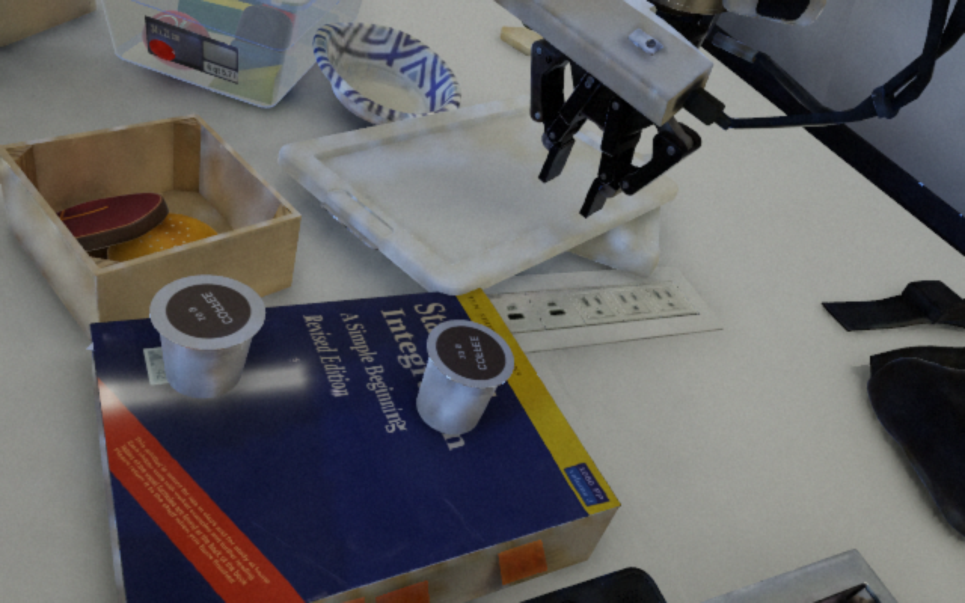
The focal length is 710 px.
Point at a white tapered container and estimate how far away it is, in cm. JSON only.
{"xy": [472, 368], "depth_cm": 36.7}
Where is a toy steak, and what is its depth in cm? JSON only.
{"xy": [110, 217], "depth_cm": 46.3}
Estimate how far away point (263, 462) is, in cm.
34.6
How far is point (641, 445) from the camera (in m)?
0.490
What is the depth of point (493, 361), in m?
0.376
